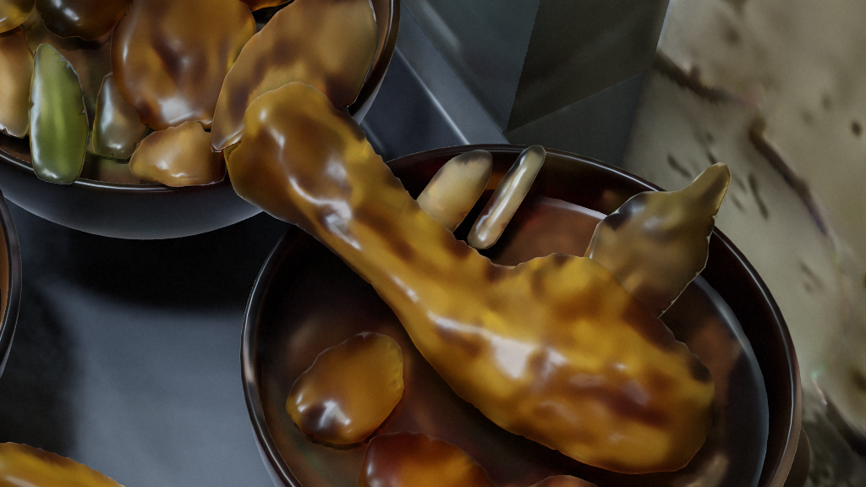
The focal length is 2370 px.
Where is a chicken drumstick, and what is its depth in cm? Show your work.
Location: (519, 338)
Edge pixels: (243, 115), (695, 454)
Size in pixels = √((695 − 243)² + (454 − 115)²) = 565 px
True size ≈ 10.9 cm
Distance = focal length × true size / size in pixels = 2370 × 10.9 / 565 = 45.7 cm
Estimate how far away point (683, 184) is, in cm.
59.5
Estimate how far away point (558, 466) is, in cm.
46.0
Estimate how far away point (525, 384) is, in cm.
44.3
